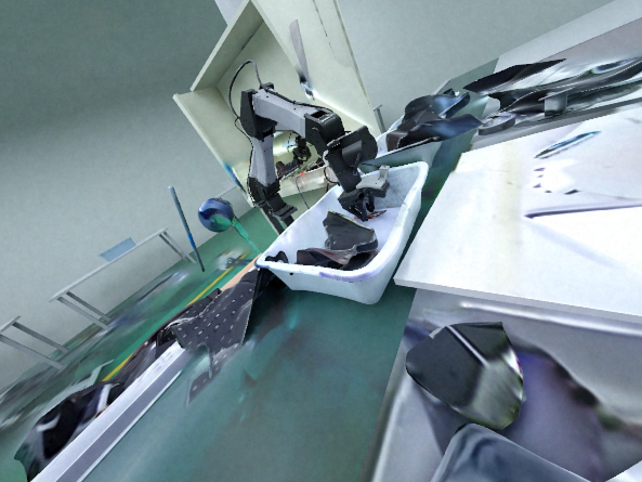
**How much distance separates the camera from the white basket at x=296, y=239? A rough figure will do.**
approx. 54 cm

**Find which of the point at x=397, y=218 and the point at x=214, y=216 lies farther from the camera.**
the point at x=214, y=216

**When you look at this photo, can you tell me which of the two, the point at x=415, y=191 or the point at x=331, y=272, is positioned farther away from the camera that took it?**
the point at x=415, y=191

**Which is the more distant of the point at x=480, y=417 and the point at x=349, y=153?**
the point at x=349, y=153

